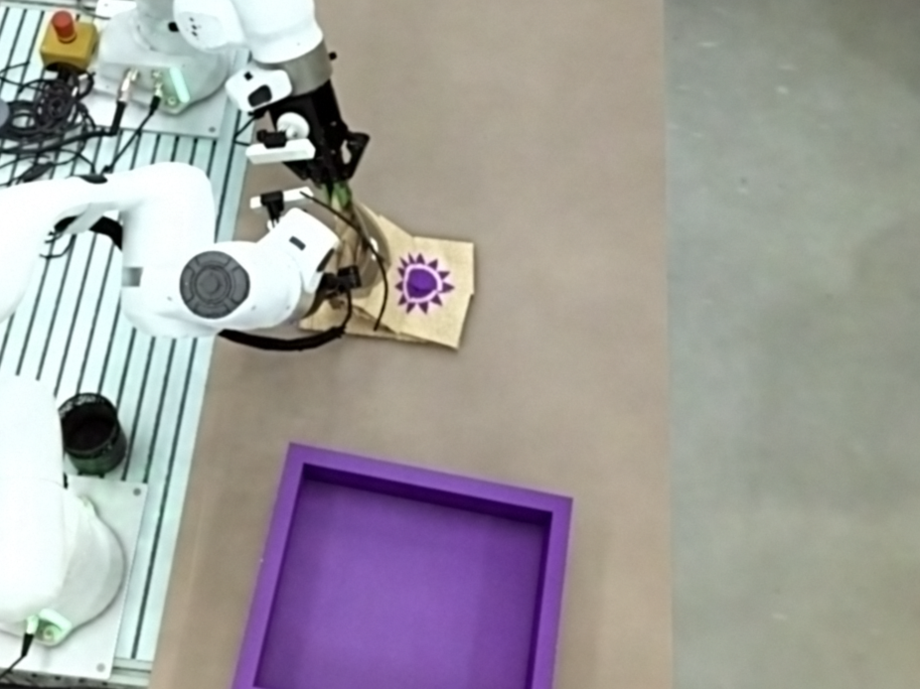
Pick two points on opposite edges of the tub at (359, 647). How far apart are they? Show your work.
True span ~ 34.7 cm
Edges: (259, 571), (558, 634)
Apparent span = sqrt((558 - 259)**2 + (634 - 571)**2) = 306 px
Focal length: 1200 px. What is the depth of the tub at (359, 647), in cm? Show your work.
Distance from the camera = focal length * true span / apparent span = 1200 * 34.7 / 306 = 136.1 cm
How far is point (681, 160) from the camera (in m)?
2.78
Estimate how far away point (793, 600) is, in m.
2.30
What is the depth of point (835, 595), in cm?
230.4
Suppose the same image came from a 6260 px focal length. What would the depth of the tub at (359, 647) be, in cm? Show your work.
Distance from the camera = focal length * true span / apparent span = 6260 * 34.7 / 306 = 709.9 cm
